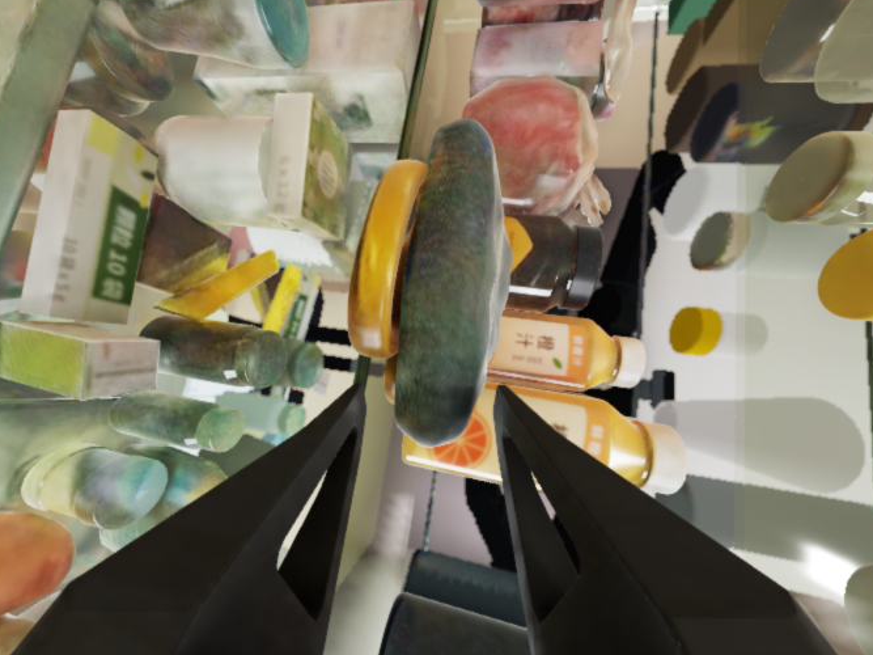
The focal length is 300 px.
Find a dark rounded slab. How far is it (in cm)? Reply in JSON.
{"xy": [462, 155], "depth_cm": 11.8}
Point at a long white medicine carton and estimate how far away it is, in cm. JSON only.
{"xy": [100, 194], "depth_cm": 21.1}
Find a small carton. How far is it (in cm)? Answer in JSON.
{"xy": [20, 347], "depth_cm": 18.2}
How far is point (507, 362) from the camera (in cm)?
23.1
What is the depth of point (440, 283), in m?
0.102
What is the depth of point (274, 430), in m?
0.302
